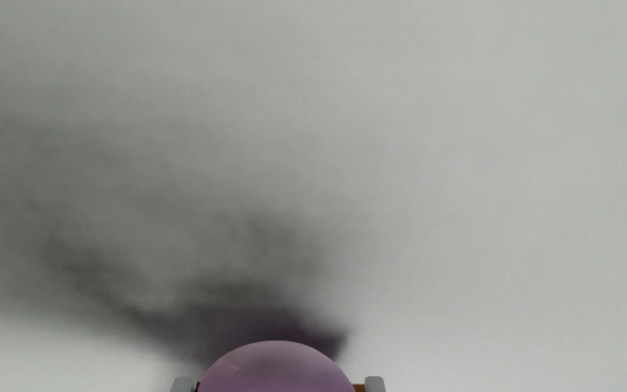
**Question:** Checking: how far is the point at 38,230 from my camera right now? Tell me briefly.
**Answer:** Around 0.099 m.

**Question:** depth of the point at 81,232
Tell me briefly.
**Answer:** Approximately 0.100 m.

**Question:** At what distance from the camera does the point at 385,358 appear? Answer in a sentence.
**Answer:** I'd estimate 0.134 m.

